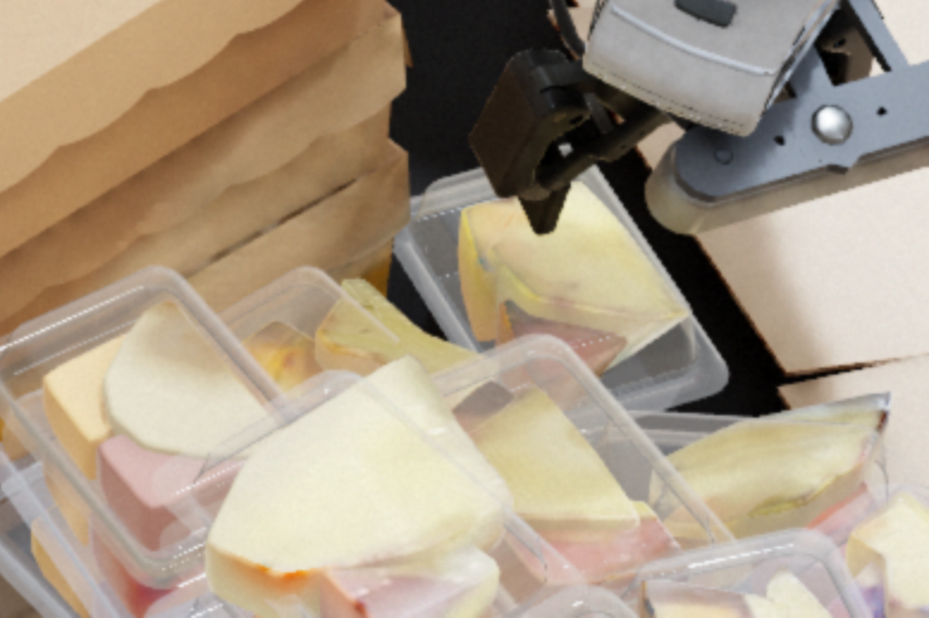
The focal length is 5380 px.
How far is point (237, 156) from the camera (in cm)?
198.7
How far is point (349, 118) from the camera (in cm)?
201.6
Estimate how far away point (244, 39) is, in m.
1.95
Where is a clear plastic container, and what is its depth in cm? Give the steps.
Pixel: (330, 459)
Edge pixels: (236, 604), (487, 459)
Size in the image = √((487 - 236)² + (604 - 459)²) = 290 px
Real size ≈ 10.2 cm
Depth = focal length × real size / size in the image = 5380 × 10.2 / 290 = 189.2 cm
